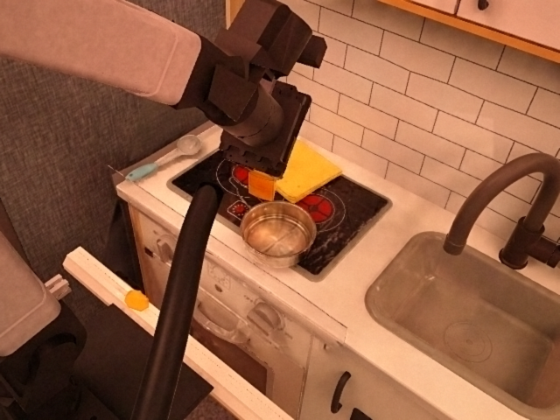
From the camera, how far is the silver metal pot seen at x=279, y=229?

0.697 m.

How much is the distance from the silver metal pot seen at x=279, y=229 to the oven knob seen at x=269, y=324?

0.125 m.

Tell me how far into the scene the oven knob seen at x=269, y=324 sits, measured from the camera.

0.667 m.

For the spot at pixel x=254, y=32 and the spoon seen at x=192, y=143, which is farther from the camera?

The spoon seen at x=192, y=143.

